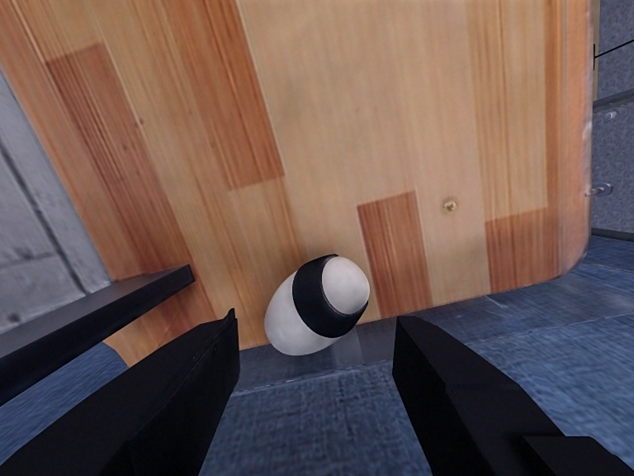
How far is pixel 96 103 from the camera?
95mm

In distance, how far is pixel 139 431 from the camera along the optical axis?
3.1 cm

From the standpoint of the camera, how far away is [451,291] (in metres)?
0.114

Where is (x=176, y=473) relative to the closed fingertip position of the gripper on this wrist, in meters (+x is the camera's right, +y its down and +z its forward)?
(-0.027, 0.008, -0.031)

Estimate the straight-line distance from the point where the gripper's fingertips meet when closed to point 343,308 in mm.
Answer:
15

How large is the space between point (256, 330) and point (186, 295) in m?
0.045

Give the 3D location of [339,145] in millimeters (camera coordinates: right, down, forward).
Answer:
(11, -44, 98)

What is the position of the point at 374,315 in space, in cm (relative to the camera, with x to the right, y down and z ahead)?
(3.3, 4.4, 11.8)

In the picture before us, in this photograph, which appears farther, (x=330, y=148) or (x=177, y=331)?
(x=177, y=331)

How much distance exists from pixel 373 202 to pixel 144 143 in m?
0.115

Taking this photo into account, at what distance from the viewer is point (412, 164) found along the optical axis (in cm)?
9.9

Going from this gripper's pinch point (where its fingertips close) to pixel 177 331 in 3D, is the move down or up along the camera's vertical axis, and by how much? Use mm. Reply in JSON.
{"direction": "down", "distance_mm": 20}

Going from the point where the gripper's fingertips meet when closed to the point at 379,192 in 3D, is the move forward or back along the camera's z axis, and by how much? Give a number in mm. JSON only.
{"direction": "forward", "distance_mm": 33}

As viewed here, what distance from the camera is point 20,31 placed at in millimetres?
89

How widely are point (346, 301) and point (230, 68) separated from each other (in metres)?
0.111

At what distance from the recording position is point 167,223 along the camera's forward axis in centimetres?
10.8

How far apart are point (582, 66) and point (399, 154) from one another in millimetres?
83

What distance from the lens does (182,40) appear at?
8.9 cm

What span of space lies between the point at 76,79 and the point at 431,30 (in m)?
0.158

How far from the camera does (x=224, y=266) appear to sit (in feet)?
0.369

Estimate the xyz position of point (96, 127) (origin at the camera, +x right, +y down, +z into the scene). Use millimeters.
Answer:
(-104, -52, 98)

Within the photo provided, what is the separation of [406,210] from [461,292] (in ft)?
0.187

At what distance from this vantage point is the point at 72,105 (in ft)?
0.314
